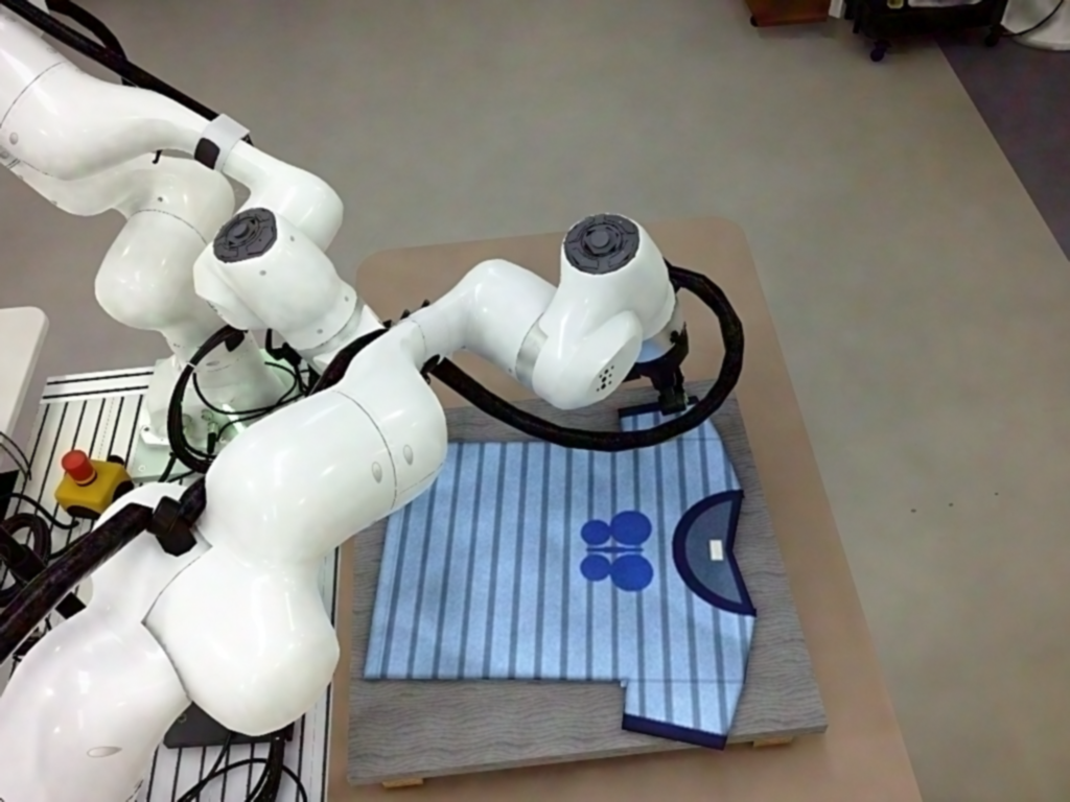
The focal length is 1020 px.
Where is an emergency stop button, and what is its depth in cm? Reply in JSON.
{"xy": [95, 494], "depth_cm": 143.7}
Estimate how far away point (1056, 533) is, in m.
2.207
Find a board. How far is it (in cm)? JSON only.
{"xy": [524, 713], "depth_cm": 100.3}
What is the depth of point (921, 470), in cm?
233.5
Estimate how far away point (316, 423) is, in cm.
73.5
